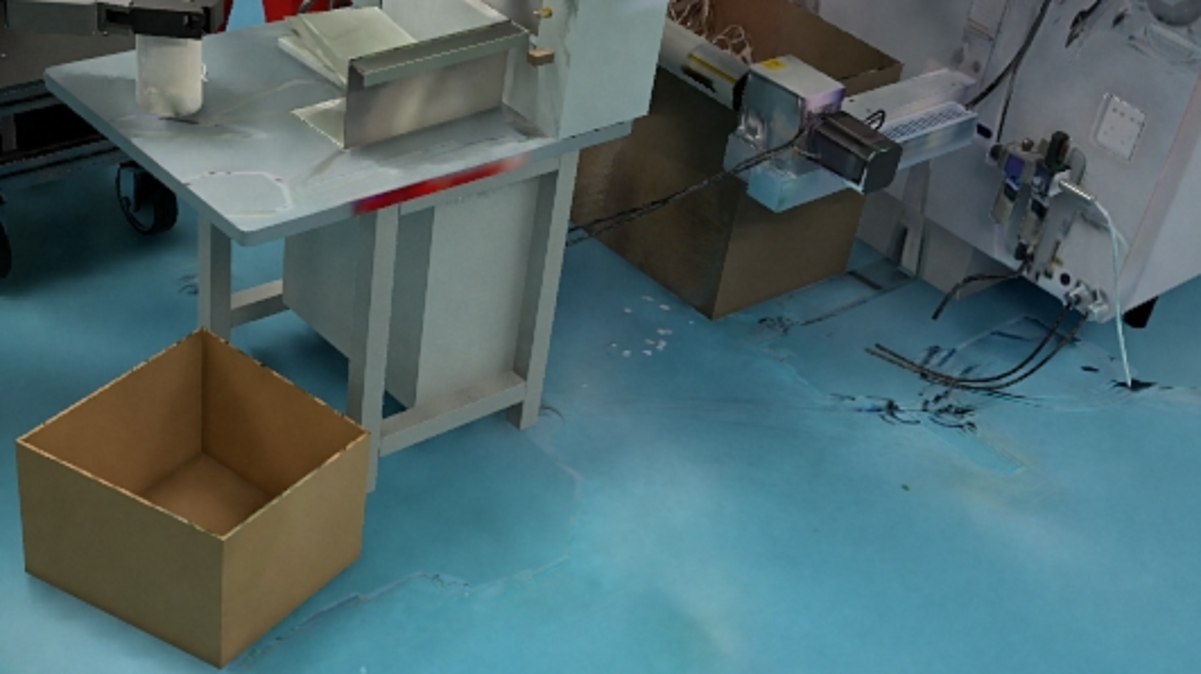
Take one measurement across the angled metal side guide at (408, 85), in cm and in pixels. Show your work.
Actual size ~ 31.4 cm
Edge pixels: (300, 117), (506, 58)
Size in the image = sqrt((506 - 300)**2 + (117 - 58)**2) = 214 px
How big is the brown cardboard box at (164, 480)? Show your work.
Actual size ~ 44.3 cm
Edge pixels: (57, 413), (327, 582)
Size in the image = sqrt((327 - 57)**2 + (582 - 413)**2) = 319 px
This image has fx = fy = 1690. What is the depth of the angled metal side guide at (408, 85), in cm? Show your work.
Distance = focal length * actual size / size in the image = 1690 * 31.4 / 214 = 248.0 cm
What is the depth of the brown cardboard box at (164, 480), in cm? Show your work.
Distance = focal length * actual size / size in the image = 1690 * 44.3 / 319 = 234.7 cm
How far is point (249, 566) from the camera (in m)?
2.277
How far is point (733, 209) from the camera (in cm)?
309.7
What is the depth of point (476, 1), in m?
2.529
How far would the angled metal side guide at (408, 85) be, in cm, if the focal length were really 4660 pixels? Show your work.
Distance = focal length * actual size / size in the image = 4660 * 31.4 / 214 = 683.8 cm
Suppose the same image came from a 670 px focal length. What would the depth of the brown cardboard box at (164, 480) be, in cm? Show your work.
Distance = focal length * actual size / size in the image = 670 * 44.3 / 319 = 93.0 cm
